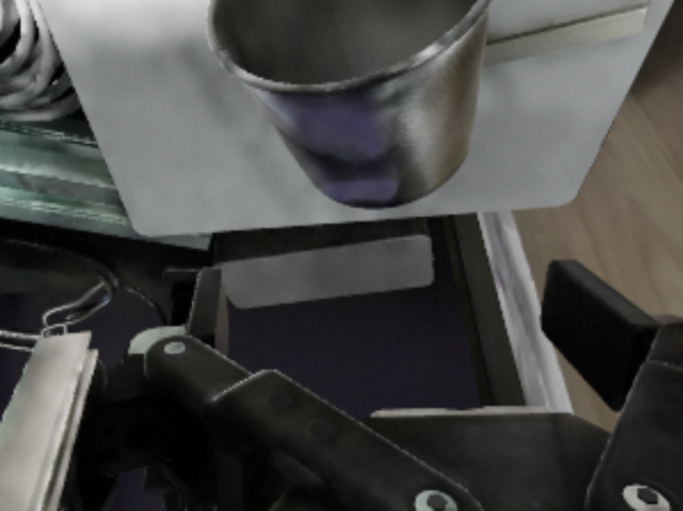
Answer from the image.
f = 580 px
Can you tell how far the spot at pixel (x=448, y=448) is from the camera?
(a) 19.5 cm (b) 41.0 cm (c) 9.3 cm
(c) 9.3 cm
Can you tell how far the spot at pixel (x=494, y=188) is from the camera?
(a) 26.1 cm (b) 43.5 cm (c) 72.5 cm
(a) 26.1 cm
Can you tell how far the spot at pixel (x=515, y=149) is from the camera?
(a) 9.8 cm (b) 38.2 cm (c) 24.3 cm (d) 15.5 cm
(c) 24.3 cm
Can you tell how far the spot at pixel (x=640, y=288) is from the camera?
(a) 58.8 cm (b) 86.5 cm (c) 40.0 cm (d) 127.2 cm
(a) 58.8 cm
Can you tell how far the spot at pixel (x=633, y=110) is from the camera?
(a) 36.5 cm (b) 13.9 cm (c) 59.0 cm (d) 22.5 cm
(c) 59.0 cm
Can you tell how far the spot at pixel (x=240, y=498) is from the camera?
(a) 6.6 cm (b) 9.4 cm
(b) 9.4 cm
